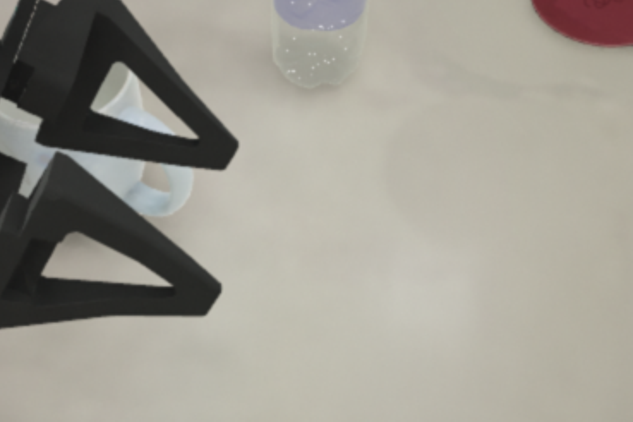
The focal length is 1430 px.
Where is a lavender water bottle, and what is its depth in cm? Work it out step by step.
Position in the image: (335, 12)
Endpoints: (271, 7), (368, 7)
Size in the image = 368 - 271 = 97 px
Actual size ≈ 5.7 cm
Depth = focal length × actual size / size in the image = 1430 × 5.7 / 97 = 84.0 cm
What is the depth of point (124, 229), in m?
0.462
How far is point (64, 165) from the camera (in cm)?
45.4
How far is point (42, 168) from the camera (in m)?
0.742
